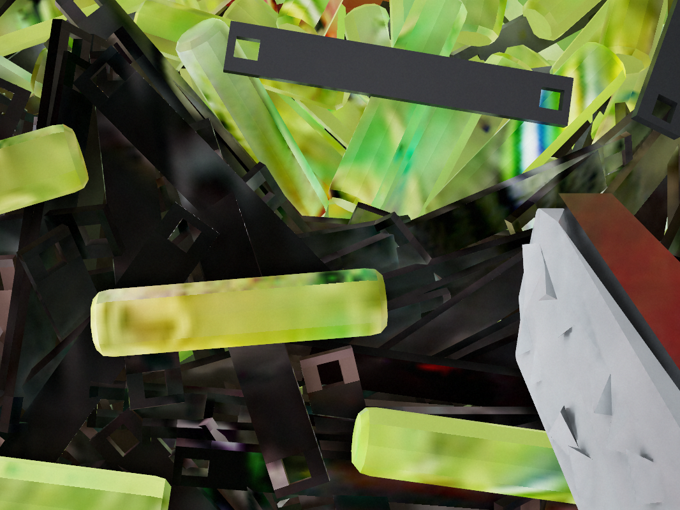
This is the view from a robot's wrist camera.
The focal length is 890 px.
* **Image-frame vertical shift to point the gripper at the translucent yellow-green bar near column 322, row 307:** down
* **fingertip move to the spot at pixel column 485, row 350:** 3.3 cm to the right / 3.6 cm down / 4.3 cm forward
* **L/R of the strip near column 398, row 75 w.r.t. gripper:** right
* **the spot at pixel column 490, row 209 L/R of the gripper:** right
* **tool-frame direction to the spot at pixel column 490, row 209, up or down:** down
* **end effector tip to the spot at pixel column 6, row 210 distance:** 5.3 cm
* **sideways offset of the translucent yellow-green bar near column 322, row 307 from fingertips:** 0.8 cm to the right
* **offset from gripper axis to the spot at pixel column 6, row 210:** 3.4 cm to the left / 1.2 cm down
